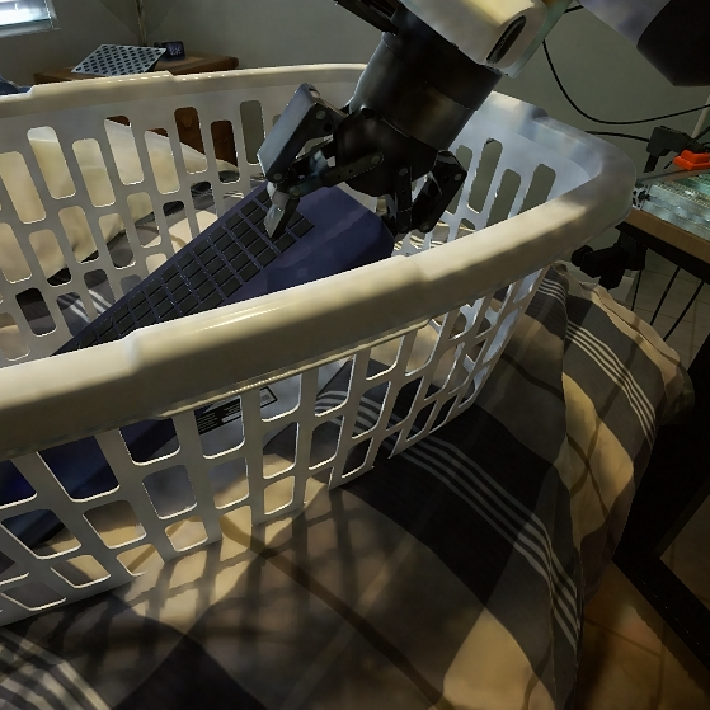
Prompt: Tell me how far into the scene the white basket @ x=330, y=321 sits, measured from the camera. No need to be exact. Answer in a sentence.
Response: Its depth is about 0.21 metres.

Prompt: Tell me how far into the scene point x=46, y=206 sits, measured from the camera. No need to be exact. Answer in a sentence.
Response: Its depth is about 0.47 metres.

Prompt: Tell me how far into the scene the white dotted board @ x=120, y=61 sits, measured from the camera. No need to be exact. Answer in a sentence.
Response: Its depth is about 1.85 metres.

Prompt: Tell me how far into the scene point x=10, y=506 sits, measured from the camera. No need to be exact. Answer in a sentence.
Response: Its depth is about 0.23 metres.

Prompt: Tell me how far into the scene point x=520, y=644 sits, measured from the camera. No need to be exact. Answer in a sentence.
Response: Its depth is about 0.40 metres.

